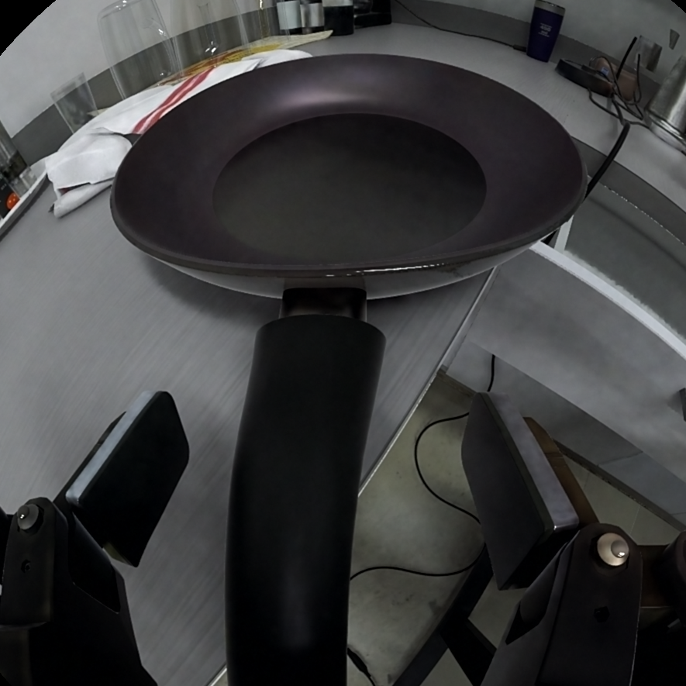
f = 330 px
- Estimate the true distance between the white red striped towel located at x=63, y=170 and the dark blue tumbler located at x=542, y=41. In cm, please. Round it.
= 99
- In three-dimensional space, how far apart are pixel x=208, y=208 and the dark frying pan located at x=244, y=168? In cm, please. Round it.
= 5
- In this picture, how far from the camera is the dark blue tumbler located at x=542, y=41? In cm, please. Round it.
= 46
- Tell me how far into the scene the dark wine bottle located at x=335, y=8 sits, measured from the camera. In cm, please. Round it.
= 48
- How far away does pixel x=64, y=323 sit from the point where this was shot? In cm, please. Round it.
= 18
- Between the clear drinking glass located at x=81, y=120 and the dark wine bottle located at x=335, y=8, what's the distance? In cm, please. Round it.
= 58
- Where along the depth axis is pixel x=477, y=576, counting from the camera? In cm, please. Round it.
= 74
